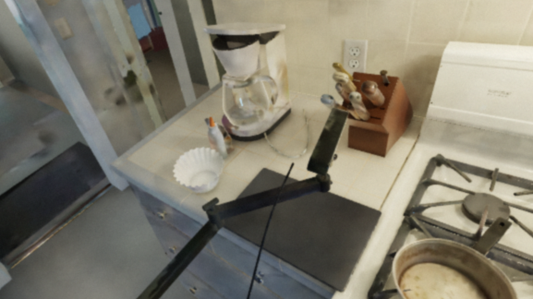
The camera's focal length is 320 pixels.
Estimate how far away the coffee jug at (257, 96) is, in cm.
98.3
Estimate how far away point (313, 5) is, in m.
0.951
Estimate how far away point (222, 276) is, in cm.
101.4
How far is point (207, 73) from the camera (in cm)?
145.4
